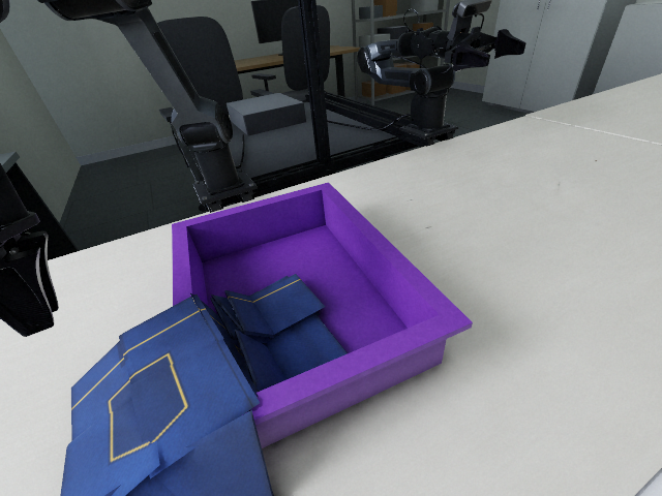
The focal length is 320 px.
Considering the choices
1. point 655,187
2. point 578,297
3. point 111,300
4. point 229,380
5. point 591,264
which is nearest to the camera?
point 229,380

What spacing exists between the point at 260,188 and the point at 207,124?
0.743ft

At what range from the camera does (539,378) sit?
0.34 metres

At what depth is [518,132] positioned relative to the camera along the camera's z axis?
90.9 centimetres

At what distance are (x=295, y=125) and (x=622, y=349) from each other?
109.9 centimetres

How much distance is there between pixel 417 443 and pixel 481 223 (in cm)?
40.1

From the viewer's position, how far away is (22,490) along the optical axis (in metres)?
0.29

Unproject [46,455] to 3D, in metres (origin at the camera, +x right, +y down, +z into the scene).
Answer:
(-0.286, 0.208, 0.319)

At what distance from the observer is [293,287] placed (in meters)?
0.45

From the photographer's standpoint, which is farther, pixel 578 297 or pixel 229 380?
pixel 578 297

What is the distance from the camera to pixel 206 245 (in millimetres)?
530

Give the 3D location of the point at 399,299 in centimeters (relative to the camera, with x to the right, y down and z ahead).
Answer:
(8.5, 6.3, 39.3)

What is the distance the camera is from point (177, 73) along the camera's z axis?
0.53 metres

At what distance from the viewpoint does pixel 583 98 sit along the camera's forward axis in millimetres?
1108

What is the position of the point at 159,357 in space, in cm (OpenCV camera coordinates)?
(-16.2, 10.4, 30.2)

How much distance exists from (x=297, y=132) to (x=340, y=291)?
0.81 metres

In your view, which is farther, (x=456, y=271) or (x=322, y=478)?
(x=456, y=271)

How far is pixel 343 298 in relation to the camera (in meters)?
0.45

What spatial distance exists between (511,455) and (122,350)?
378 millimetres

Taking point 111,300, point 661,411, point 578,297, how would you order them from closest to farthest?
point 661,411 < point 578,297 < point 111,300

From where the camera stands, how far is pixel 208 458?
0.24 meters

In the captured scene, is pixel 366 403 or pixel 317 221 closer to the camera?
pixel 366 403

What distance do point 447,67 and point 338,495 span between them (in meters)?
0.93
